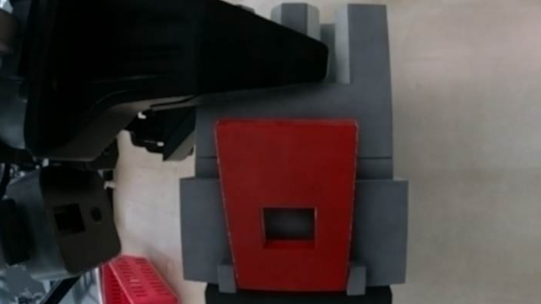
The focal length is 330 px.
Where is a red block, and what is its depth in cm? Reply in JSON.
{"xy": [268, 221], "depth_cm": 8.4}
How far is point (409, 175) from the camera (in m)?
0.15
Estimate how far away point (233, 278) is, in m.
0.08
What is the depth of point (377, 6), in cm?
9.7
